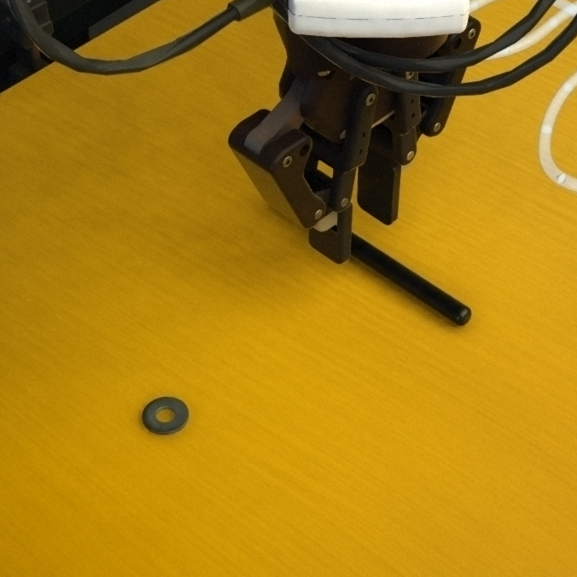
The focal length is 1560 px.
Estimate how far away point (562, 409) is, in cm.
69.7
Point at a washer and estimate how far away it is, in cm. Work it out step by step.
Location: (181, 413)
Edge pixels: (141, 416), (189, 416)
Size in pixels = 189 - 141 = 48 px
Physical size ≈ 2.1 cm
Distance = focal length · physical size / size in pixels = 1560 · 2.1 / 48 = 68.2 cm
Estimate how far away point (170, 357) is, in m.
0.710
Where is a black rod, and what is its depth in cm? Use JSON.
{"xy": [389, 273], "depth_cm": 74.1}
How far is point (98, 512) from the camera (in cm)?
64.9
